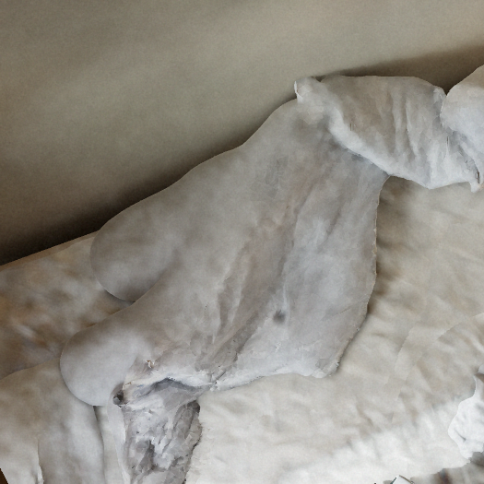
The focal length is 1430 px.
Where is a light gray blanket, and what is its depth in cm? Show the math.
Position in the image: (261, 302)
Endpoints: (221, 153), (361, 327)
Size in the image = √((361 - 221)² + (327 - 153)²) = 223 px
True size ≈ 64.0 cm
Depth = focal length · true size / size in the image = 1430 · 64.0 / 223 = 410.4 cm
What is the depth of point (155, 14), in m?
3.371
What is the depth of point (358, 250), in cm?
405.2
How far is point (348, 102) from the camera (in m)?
4.050
